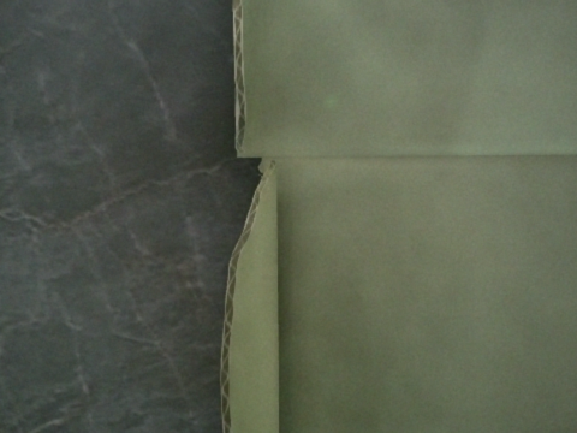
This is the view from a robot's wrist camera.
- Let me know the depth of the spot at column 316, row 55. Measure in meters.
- 0.111 m.
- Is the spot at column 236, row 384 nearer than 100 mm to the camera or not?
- Yes.
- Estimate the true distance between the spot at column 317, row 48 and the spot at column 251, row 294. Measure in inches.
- 1.9 in.
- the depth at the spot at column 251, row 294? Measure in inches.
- 3.4 in.
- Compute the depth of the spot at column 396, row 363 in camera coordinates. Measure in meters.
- 0.110 m.
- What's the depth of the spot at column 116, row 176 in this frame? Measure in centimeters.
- 13.4 cm.
